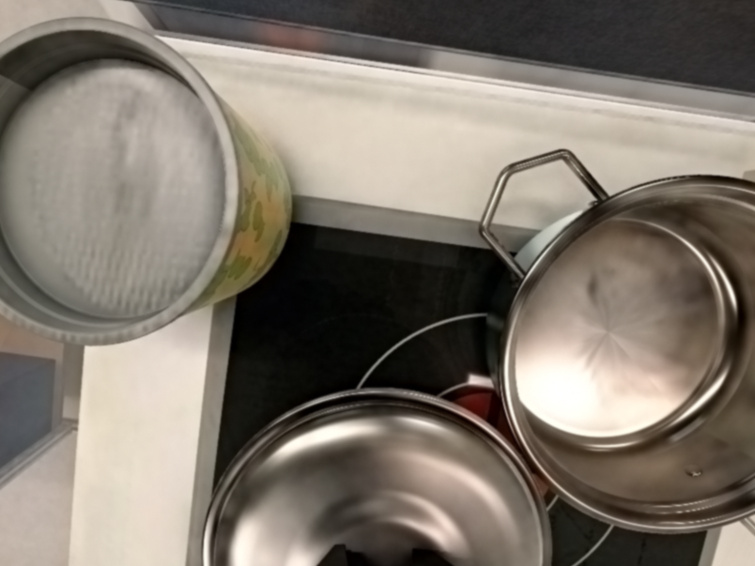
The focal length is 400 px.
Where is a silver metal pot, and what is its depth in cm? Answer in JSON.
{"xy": [596, 380], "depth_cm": 13.8}
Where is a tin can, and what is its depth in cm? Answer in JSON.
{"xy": [94, 119], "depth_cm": 9.0}
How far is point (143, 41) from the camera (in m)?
0.08
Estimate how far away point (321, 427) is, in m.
0.10
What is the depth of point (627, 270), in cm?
13.4
